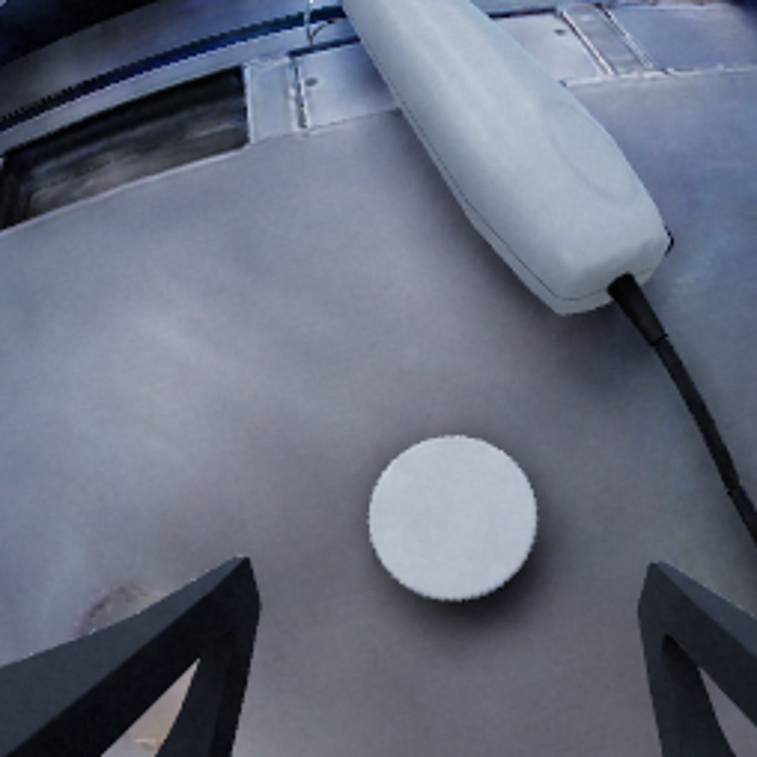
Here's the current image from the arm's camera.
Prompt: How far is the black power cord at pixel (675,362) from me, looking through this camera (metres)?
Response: about 0.157 metres

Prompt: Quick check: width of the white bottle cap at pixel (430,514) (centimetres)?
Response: about 4.5 centimetres

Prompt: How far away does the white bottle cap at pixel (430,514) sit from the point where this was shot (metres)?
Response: about 0.149 metres

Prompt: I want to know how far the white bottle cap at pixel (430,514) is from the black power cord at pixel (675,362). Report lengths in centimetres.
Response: about 8.1 centimetres

